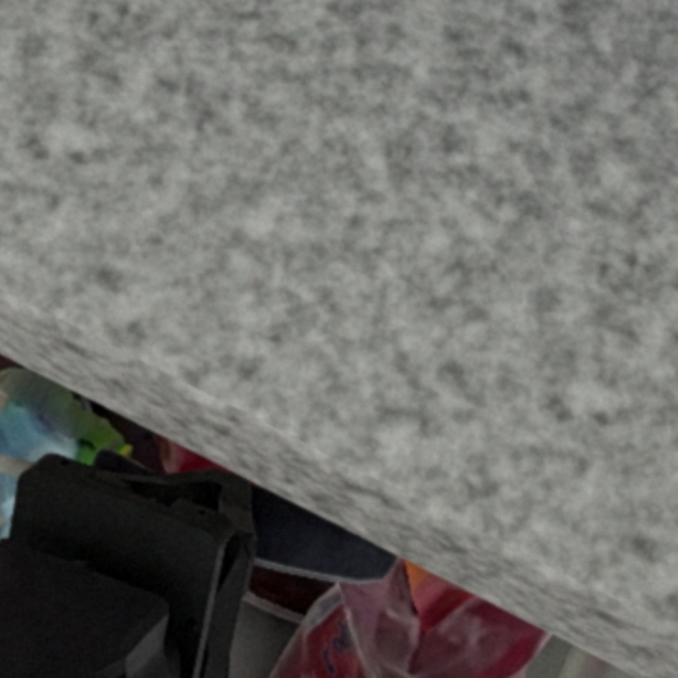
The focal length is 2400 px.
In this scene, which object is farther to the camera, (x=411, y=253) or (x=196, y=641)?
(x=196, y=641)

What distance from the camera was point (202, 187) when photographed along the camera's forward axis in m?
0.44

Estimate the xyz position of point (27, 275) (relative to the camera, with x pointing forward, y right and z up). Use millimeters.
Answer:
(431, -56, 11)

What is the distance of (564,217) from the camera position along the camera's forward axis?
0.45 m

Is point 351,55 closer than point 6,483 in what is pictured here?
Yes

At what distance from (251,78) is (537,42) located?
0.184 ft

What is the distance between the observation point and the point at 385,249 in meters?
0.44

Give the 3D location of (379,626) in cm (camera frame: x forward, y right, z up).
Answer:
(99.9, 1.7, -11.9)

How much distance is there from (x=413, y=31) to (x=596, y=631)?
0.390 feet

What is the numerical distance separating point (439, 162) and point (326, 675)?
0.64 m

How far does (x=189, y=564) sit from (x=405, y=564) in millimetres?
312

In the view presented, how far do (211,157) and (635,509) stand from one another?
0.10m

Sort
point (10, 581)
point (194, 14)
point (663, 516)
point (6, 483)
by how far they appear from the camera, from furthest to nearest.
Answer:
1. point (6, 483)
2. point (10, 581)
3. point (194, 14)
4. point (663, 516)

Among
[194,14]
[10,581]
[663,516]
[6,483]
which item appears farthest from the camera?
[6,483]

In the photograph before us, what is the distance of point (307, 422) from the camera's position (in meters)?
0.43

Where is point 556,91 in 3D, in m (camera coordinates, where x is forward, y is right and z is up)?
(0.458, 0.041, 0.047)

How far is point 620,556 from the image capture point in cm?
42.3

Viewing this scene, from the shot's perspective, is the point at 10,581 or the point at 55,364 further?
the point at 10,581

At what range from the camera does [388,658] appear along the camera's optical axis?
1000 millimetres

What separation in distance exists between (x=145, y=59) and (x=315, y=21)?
34 mm

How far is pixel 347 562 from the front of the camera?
0.79 metres

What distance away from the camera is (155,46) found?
0.45m

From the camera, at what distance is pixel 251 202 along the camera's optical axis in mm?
441
